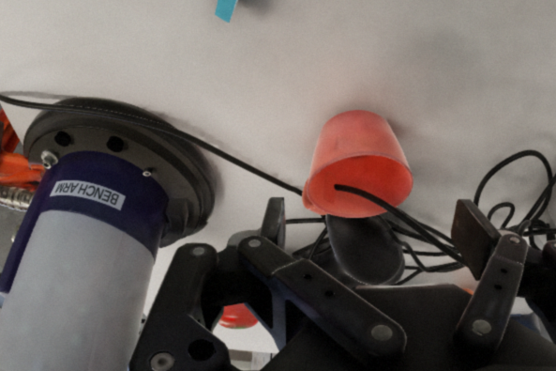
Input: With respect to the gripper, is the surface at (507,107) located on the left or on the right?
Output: right
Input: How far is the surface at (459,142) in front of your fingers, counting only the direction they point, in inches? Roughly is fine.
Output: roughly 2 inches
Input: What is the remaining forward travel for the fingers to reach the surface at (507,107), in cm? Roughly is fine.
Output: roughly 4 centimetres
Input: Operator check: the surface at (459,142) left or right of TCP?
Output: right
